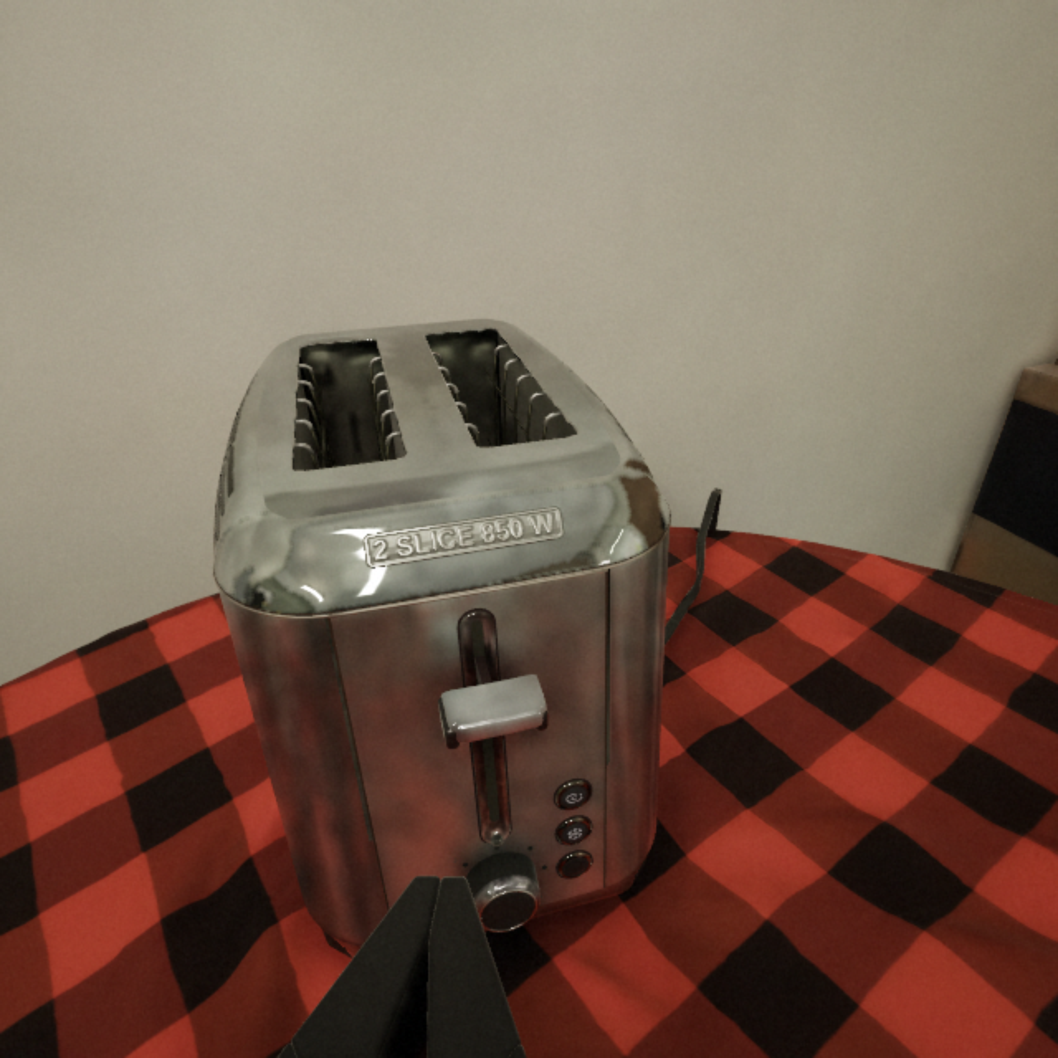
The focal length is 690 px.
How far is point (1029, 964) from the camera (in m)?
0.258
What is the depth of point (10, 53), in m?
0.370
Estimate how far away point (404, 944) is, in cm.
9.5
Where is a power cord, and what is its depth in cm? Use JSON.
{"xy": [711, 508], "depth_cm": 54.7}
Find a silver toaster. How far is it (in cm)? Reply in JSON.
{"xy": [528, 576], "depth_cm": 20.1}
